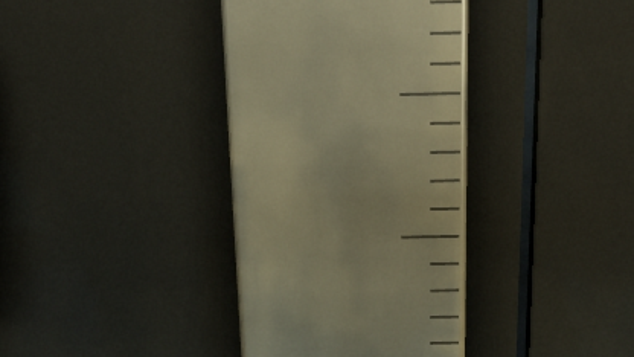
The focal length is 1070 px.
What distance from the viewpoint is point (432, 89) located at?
0.070 m

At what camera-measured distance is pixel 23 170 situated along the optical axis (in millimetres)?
79

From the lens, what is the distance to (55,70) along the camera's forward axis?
7.7cm

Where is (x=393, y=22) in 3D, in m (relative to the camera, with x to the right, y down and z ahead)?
(0.005, -0.010, 0.069)

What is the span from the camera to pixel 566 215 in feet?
0.258

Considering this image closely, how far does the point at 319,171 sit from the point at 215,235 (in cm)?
1.2

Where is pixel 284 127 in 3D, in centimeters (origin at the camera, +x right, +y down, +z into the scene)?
(-0.2, -0.3, 7.2)

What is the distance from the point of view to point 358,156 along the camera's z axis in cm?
7.2

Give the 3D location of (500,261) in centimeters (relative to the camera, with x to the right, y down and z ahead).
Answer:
(1.4, 0.6, 8.0)

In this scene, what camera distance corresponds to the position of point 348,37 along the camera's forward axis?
0.070m

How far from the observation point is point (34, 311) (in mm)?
82

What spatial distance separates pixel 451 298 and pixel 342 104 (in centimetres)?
1.6

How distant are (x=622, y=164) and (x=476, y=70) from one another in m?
0.013

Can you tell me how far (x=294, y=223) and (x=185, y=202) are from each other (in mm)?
10

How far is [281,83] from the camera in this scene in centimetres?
7.1

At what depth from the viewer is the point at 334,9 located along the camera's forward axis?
69 mm
